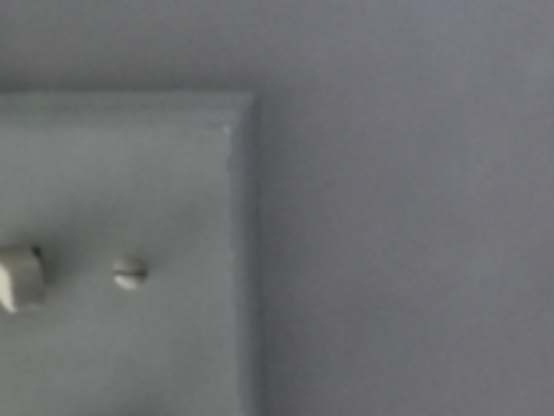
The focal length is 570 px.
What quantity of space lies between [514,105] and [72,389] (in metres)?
0.12

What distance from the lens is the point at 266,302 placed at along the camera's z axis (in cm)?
12.2

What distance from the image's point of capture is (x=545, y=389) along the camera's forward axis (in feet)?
0.46

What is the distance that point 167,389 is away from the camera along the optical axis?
0.12 meters

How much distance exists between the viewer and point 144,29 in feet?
0.36

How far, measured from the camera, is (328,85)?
0.381 feet

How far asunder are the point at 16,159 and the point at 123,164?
0.02m

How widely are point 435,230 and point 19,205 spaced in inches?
3.53

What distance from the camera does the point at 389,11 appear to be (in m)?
0.12

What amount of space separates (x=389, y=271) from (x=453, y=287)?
1.7 centimetres

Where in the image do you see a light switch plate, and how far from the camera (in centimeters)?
(174, 401), 11.6 centimeters

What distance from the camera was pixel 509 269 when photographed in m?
0.13

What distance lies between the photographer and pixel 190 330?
0.375 ft

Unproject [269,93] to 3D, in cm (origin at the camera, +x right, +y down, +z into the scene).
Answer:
(-0.2, -2.3, 11.5)

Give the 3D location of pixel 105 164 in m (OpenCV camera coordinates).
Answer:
(-0.033, -0.008, 0.106)
